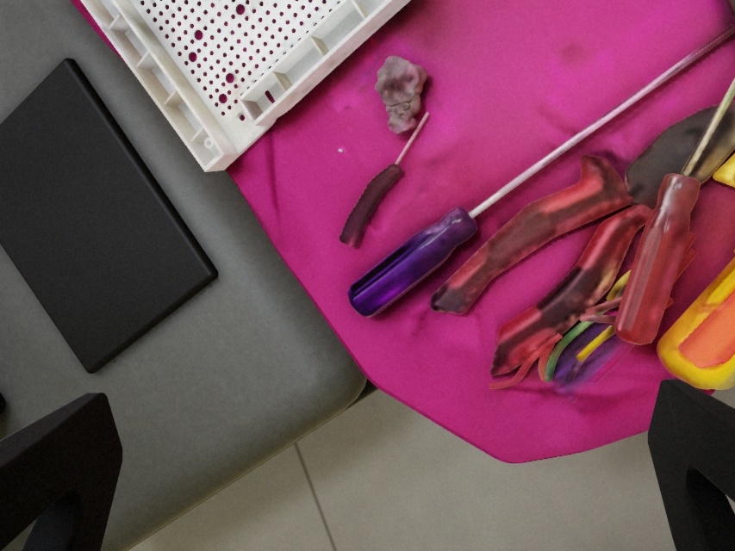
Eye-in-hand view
range to the purple screwdriver seen at (444, 238) (cm): 32.1
range to the white perforated plastic panel seen at (125, 16) (cm): 34.1
range to the red handled screwdriver seen at (671, 240) (cm): 28.2
range to the red black pliers seen at (513, 343) (cm): 32.7
range to the point at (342, 396) (cm): 51.3
range to the point at (510, 342) (cm): 32.7
